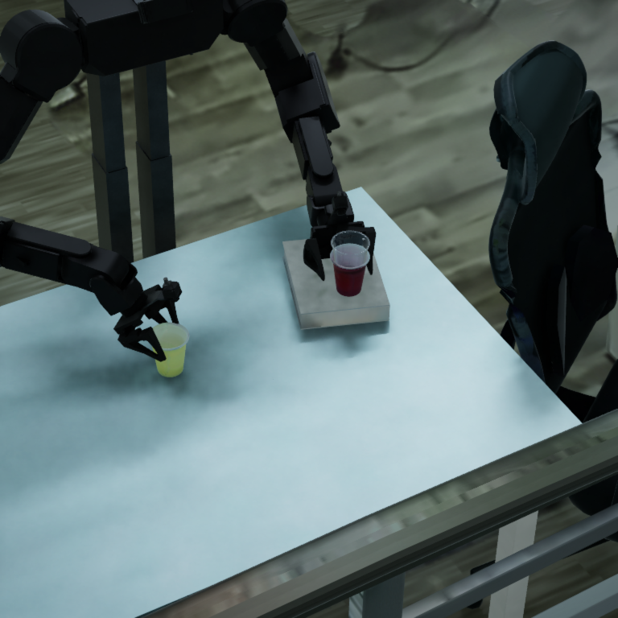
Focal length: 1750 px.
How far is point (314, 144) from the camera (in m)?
3.403
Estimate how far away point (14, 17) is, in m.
3.062
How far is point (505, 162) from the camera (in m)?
3.263
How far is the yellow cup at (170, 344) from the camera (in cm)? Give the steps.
True span ≈ 9.9 cm
Endpoints: (170, 322), (170, 377)
Span in the image = 377 − 322 = 55 px
Depth = focal length × true span / span in the image = 1750 × 9.9 / 55 = 315.0 cm
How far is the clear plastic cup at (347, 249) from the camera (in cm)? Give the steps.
True span ≈ 6.5 cm
Endpoints: (333, 249), (368, 249)
Span in the image = 368 − 333 = 35 px
Depth = focal length × true span / span in the image = 1750 × 6.5 / 35 = 325.0 cm
